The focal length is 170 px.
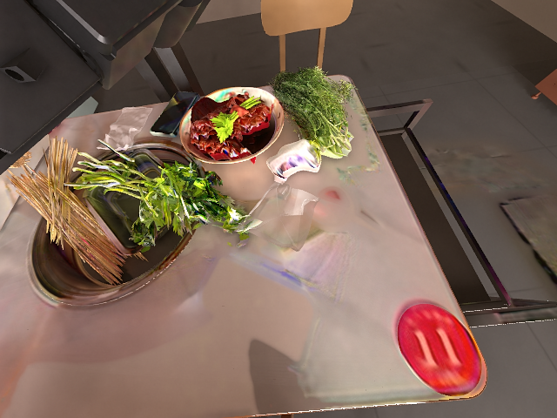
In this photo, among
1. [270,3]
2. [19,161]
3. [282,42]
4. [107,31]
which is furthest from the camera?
[282,42]

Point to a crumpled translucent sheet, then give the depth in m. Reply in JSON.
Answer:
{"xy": [127, 131], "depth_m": 0.462}

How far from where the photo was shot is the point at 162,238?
1.294ft

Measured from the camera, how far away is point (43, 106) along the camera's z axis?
13.9 centimetres

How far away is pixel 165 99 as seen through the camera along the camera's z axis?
0.614 meters

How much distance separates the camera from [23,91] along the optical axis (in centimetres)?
12.8

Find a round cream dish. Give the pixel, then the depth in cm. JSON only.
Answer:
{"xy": [277, 112], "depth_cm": 38.8}

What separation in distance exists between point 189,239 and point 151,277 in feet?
0.292

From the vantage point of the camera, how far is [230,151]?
336mm

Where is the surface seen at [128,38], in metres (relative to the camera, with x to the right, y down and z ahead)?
(-0.128, -0.146, 0.141)

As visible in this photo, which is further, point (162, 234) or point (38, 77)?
point (162, 234)

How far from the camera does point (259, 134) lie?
376 millimetres

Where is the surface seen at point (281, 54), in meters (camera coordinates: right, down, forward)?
(0.017, -0.861, 0.922)

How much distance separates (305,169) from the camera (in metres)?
0.359

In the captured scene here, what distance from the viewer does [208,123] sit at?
37.5 cm

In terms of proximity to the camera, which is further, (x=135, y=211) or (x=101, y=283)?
(x=135, y=211)

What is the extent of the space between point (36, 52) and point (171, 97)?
1.974 feet

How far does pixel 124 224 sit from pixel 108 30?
0.399 meters

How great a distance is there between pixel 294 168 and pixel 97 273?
500mm
